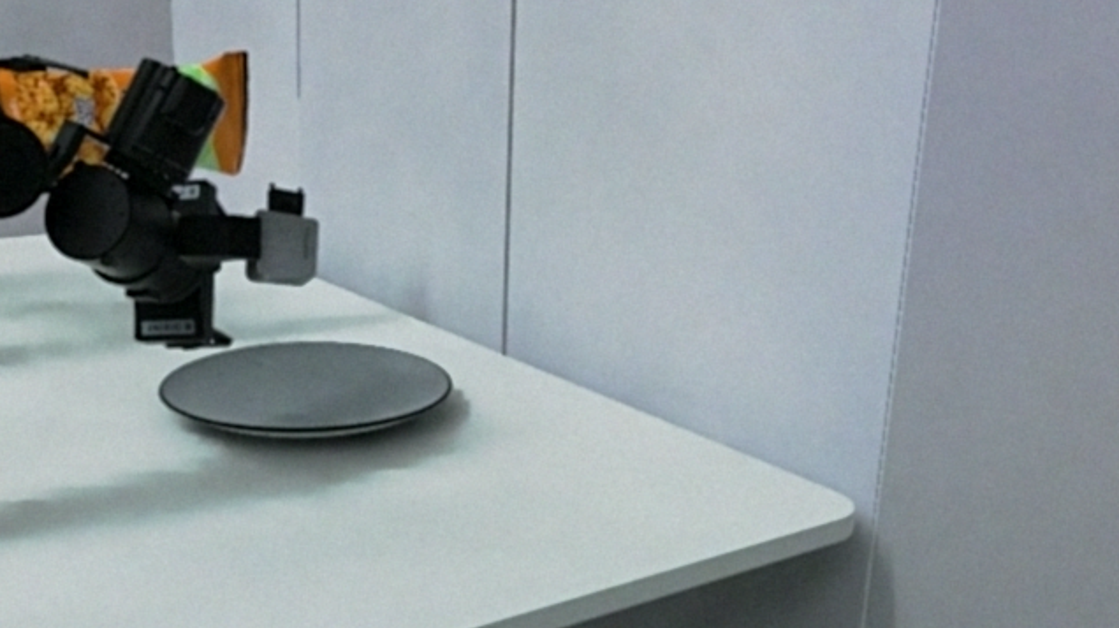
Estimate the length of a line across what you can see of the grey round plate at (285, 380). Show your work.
Physical span ≈ 22.4 cm
Opposite edges: (158, 388), (452, 388)
Span in pixels = 452 - 158 = 294 px
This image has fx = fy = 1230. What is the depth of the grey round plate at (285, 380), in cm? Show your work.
Depth = focal length · physical span / span in pixels = 1230 · 22.4 / 294 = 93.7 cm
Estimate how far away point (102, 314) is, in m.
1.238
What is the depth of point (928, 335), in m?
0.743
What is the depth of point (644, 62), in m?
0.913
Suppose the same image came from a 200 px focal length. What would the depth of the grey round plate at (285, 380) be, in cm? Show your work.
Depth = focal length · physical span / span in pixels = 200 · 22.4 / 294 = 15.2 cm
